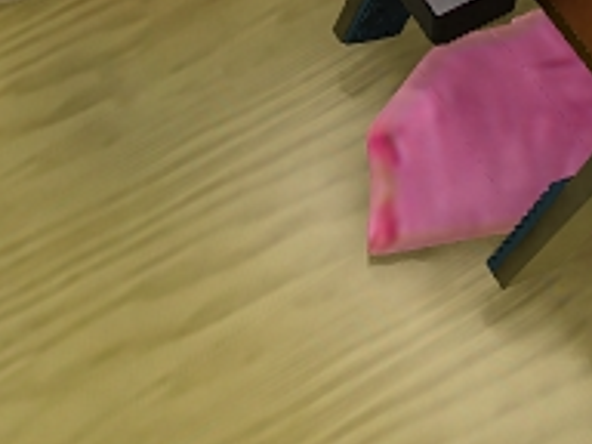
In camera coordinates, the spot at pixel (x=470, y=87) has a depth of 34.8 cm.
Along the camera's viewing axis, the spot at pixel (x=10, y=1) is 40.1 cm out.
Along the camera's viewing axis, the spot at pixel (x=562, y=186) is 28.2 cm out.
In this image, the depth of the spot at pixel (x=547, y=161) is roughly 33.6 cm.
Seen from the camera, the spot at pixel (x=473, y=124) lies at a depth of 34.3 cm.
From the spot at pixel (x=454, y=146) to the spot at pixel (x=547, y=161) it is 2.9 cm.
The range from the camera to the spot at pixel (x=454, y=146) is 34.2 cm.
